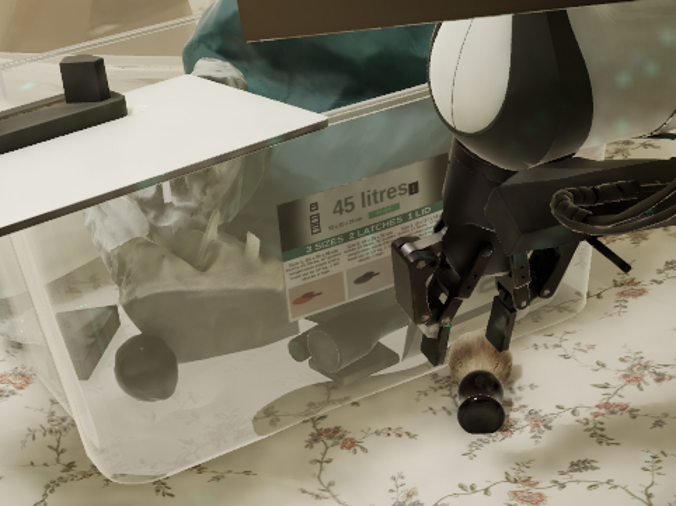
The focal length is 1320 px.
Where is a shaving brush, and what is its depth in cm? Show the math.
Location: (487, 395)
Endpoints: (453, 381), (506, 381)
Size in pixels = 506 - 453 = 53 px
Real size ≈ 4.3 cm
Depth = focal length · real size / size in pixels = 1320 · 4.3 / 53 = 107.1 cm
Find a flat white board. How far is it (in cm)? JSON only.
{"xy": [208, 119], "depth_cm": 96.2}
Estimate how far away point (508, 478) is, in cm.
94.4
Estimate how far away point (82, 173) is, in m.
0.890
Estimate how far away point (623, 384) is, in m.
1.046
